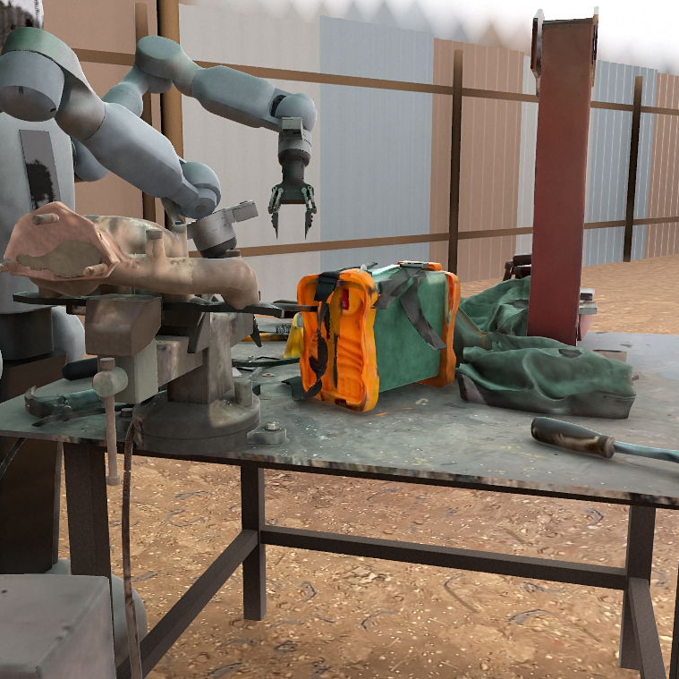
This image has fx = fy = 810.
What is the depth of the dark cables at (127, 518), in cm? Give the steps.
True size ≈ 25.2 cm
Opposite edges: (126, 603), (129, 426)
Apparent size = √((129 - 126)² + (603 - 426)²) = 177 px
Distance = focal length × true size / apparent size = 810 × 25.2 / 177 = 115.3 cm
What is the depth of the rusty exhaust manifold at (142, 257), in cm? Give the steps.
True size ≈ 25.9 cm
Opposite edges: (5, 250), (246, 263)
Apparent size = √((246 - 5)² + (263 - 250)²) = 241 px
Distance = focal length × true size / apparent size = 810 × 25.9 / 241 = 87.0 cm
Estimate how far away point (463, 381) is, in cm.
130.7
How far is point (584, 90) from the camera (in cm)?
133.7
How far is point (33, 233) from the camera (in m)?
0.860
